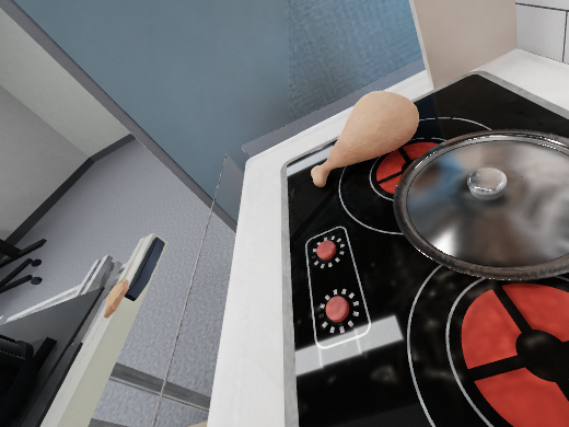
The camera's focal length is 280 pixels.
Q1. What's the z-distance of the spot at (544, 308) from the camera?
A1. 4.0 inches

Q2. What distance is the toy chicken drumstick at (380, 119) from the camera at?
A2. 6.7 inches

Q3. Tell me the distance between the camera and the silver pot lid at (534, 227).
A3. 4.5 inches

